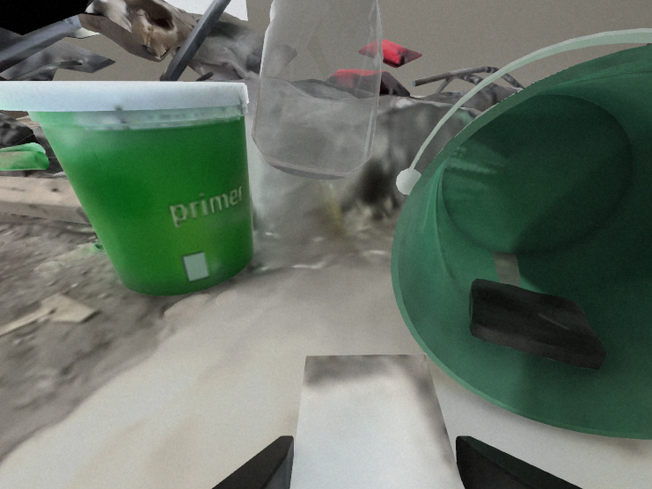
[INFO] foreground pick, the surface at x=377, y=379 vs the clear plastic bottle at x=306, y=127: the surface at x=377, y=379
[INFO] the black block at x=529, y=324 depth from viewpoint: 19 centimetres
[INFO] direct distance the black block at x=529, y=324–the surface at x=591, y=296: 8 centimetres
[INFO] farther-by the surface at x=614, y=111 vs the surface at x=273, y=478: 17 centimetres
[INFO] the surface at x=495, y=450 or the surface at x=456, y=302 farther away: the surface at x=456, y=302
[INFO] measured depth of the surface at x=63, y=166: 28 centimetres
